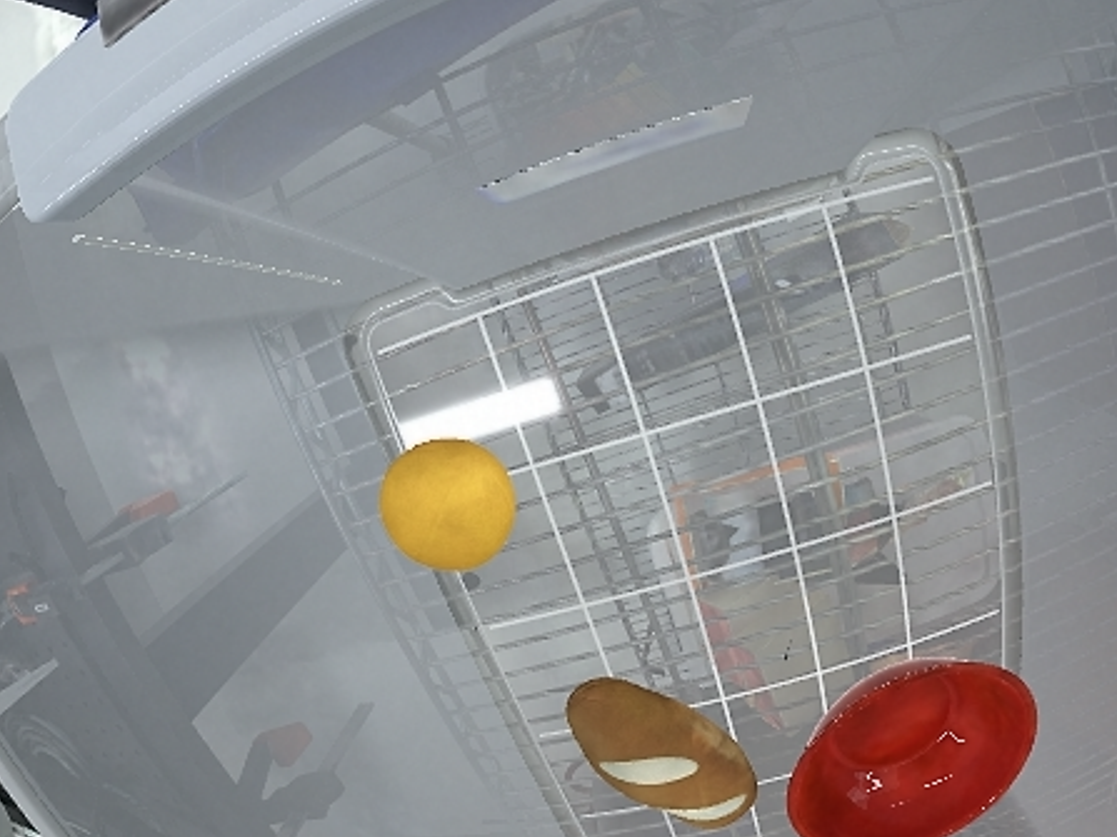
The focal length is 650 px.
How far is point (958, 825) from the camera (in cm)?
31.4
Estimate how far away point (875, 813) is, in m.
0.35
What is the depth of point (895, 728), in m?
0.35
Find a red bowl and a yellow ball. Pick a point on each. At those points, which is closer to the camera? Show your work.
Red bowl: at (933, 750), depth ≈ 35.2 cm
Yellow ball: at (443, 478), depth ≈ 27.8 cm
Depths: 27.8 < 35.2
Answer: yellow ball
